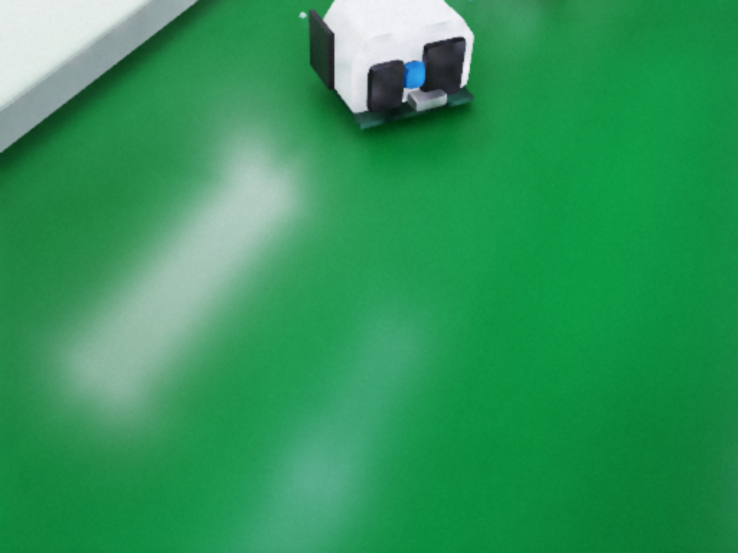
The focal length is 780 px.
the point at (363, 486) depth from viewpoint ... 12.2cm
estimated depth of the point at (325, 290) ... 15.1cm
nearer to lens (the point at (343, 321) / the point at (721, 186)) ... the point at (343, 321)
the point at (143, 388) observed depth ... 13.4cm
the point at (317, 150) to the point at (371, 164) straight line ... 1.3cm
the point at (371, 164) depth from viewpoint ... 17.8cm
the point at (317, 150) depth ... 18.1cm
